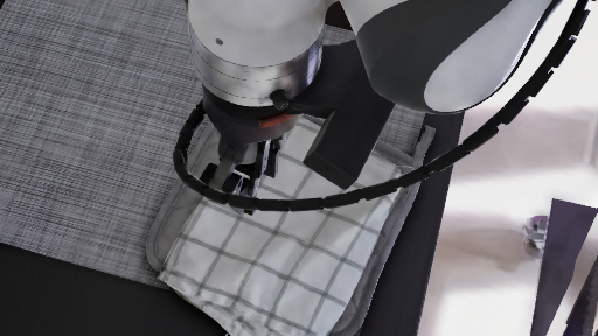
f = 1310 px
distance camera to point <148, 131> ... 1.3 meters
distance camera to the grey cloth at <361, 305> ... 1.2 meters
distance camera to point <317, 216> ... 1.2 meters
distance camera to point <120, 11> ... 1.3 meters
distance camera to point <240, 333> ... 1.1 meters
